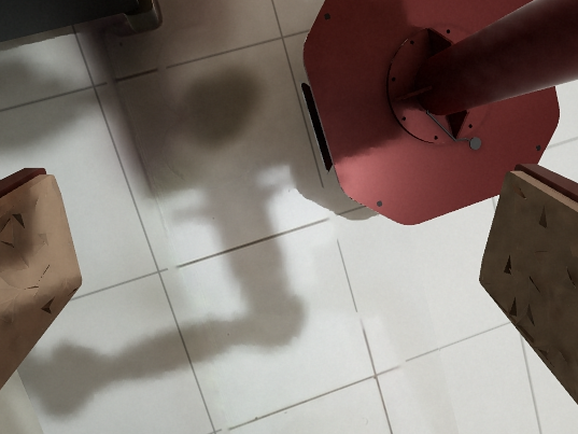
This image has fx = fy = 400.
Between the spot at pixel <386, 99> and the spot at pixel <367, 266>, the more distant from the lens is the spot at pixel <367, 266>.
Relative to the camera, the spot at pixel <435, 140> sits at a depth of 898 mm.
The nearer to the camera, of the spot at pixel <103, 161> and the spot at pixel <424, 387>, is the spot at pixel <103, 161>.
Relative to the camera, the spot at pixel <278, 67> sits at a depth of 1063 mm.
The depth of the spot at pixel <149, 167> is 1023 mm.
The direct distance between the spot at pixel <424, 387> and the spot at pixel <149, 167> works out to 1051 mm.
